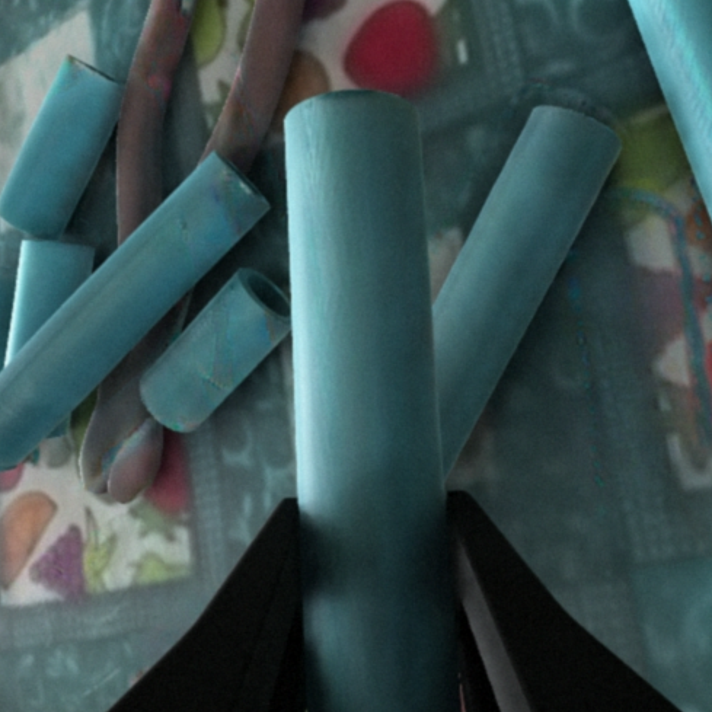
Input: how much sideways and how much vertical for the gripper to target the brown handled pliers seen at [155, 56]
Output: left 6.3 cm / up 4.7 cm
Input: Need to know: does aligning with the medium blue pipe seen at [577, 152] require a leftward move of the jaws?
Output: no
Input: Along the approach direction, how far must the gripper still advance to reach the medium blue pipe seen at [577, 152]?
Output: 6.4 cm
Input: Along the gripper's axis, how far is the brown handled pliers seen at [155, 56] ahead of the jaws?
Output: 14.2 cm
